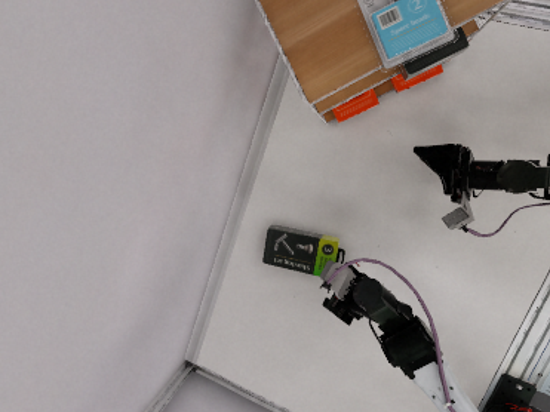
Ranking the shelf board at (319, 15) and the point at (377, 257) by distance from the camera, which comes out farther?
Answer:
The point at (377, 257)
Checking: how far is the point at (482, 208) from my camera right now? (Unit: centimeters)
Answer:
Roughly 102.6 centimeters
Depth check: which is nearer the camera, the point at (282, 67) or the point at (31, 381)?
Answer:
The point at (31, 381)
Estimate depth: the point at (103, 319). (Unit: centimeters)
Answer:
Roughly 59.2 centimeters
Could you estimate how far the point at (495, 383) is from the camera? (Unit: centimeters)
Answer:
Roughly 107.3 centimeters
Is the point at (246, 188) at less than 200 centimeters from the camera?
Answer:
Yes
